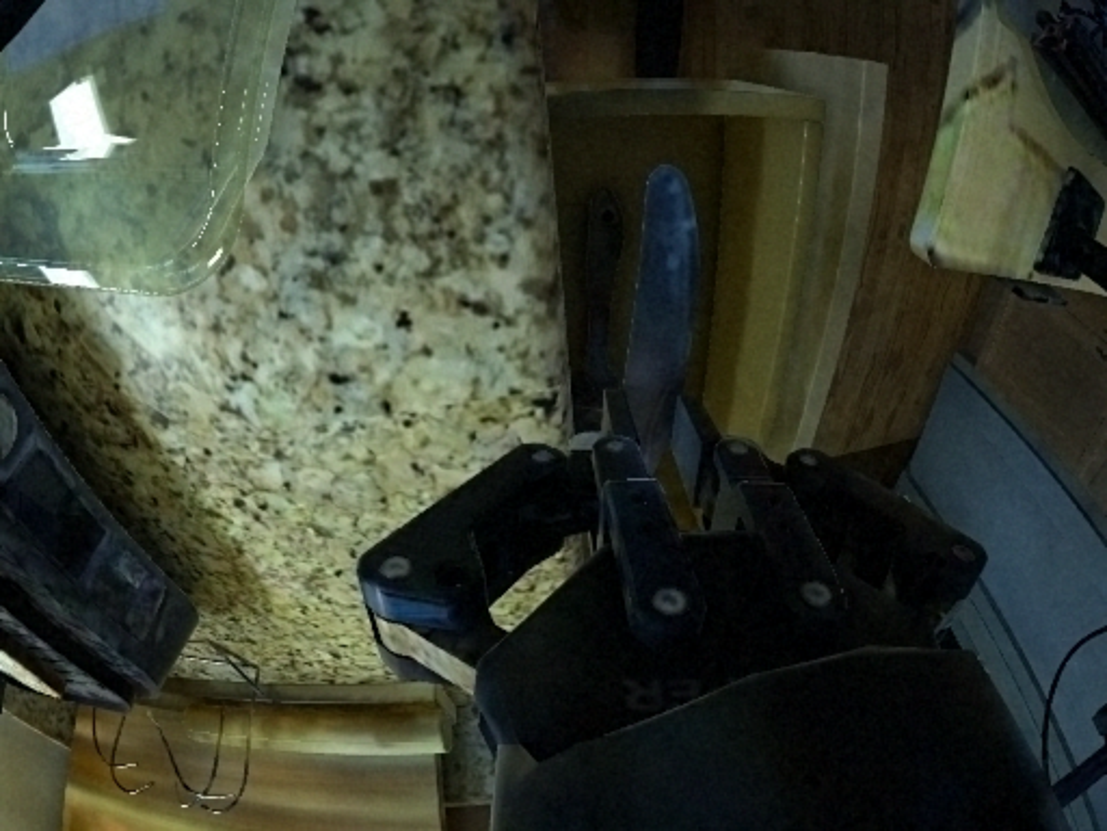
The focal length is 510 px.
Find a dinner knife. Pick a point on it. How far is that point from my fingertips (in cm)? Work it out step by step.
Where the fingertips would meet: pixel (648, 418), depth ~ 17.2 cm
Dinner knife: pixel (673, 223), depth ~ 13.4 cm
Ahead = object depth - fingertip depth = 13.4 - 17.2 = -3.8 cm
Right of the fingertips ~ 0.2 cm
Down from the fingertips ~ -5.5 cm
Total distance = sqrt(ahead**2 + right**2 + down**2) = sqrt((-3.8)**2 + 0.2**2 + (-5.5)**2) = 6.7 cm
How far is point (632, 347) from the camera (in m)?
0.156
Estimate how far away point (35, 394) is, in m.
0.164
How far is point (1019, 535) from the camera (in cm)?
116.6
